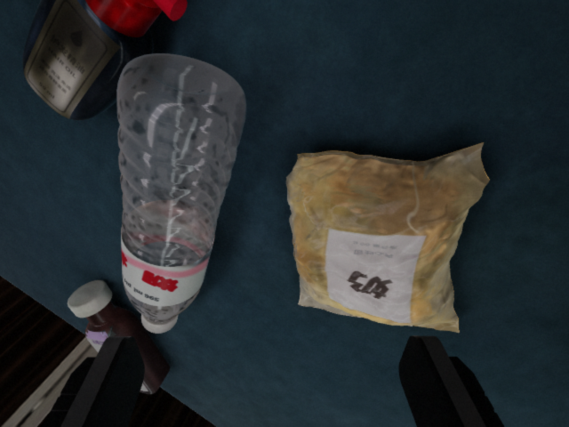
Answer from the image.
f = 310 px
What distance separates the beige food bag seen at (358, 255) from the camera in millimeters? Leave out the unit.

157

in the picture how much farther away the spot at (109, 203) is than the spot at (551, 56)
[millimeters] Leave out the unit.

136

Is the clear water bottle seen at (174, 139) nearer the camera than the spot at (330, 249) is? Return a boolean.

true

Give me the range from the camera to the spot at (556, 52). [millimeters] Leave out the unit.

125

